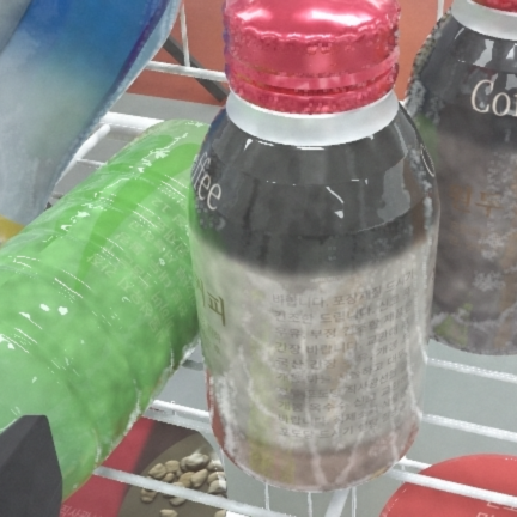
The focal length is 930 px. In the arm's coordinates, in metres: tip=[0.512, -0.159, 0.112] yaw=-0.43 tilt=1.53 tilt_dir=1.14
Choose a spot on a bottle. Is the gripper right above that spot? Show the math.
Bottle: at (300, 382)
Going straight down, the gripper lands: below the picture
Gap right in the picture ≈ -0.001 m
Gap up in the picture ≈ 0.077 m
Picture right, in the arm's axes = (cos(yaw), sin(yaw)) = (cos(-0.43), sin(-0.43)) = (0.909, -0.417)
Picture up, in the arm's axes = (-sin(yaw), cos(yaw)) = (0.417, 0.909)
Move = gap right * picture right + gap up * picture up = -0.001 * (0.909, -0.417) + 0.077 * (0.417, 0.909) = (0.031, 0.070) m
New position = tip + move = (0.512, -0.159) + (0.031, 0.070) = (0.543, -0.089) m
Length of the move = sqrt(0.031^2 + 0.070^2) = 0.077 m
Lined up (within 0.02 m)? 0.077 >= 0.02, so no
